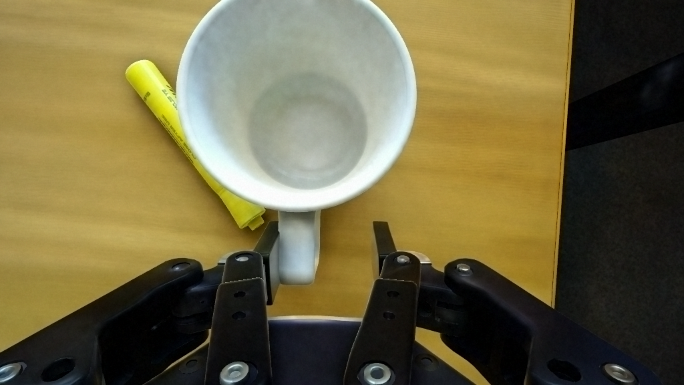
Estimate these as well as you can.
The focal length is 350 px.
[request] Say whether the white cup located at (345, 106) sits closer to the lens than the spot at pixel (667, 351) does.
[reply] yes
[request] Depth to the spot at pixel (450, 202), please.
[reply] roughly 9.1 inches
[request] Let me know whether the spot at pixel (565, 374) is farther from the camera than 1.4 inches.
[reply] yes
